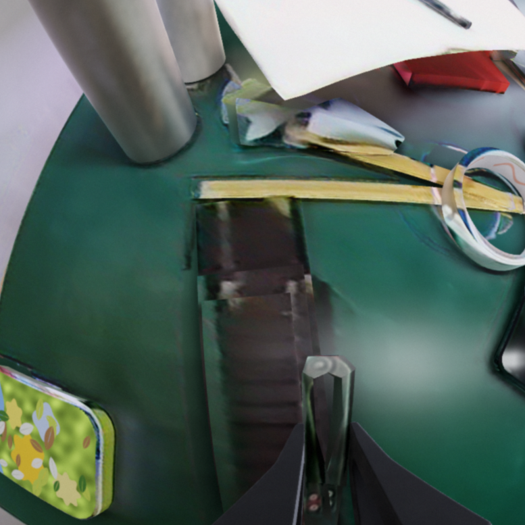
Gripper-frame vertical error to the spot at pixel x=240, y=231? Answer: 6.3 centimeters up
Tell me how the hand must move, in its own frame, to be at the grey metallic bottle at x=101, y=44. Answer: 11.8 centimeters to the left; 18.0 centimeters up; 5.3 centimeters forward
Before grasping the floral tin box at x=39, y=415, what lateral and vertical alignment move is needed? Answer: 17.9 centimeters to the left; 3.3 centimeters down
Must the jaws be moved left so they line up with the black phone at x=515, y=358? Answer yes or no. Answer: no
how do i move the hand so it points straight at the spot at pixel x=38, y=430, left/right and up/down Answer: 18.0 centimeters to the left; 4.1 centimeters down
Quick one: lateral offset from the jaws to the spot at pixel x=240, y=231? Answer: 5.0 centimeters to the left
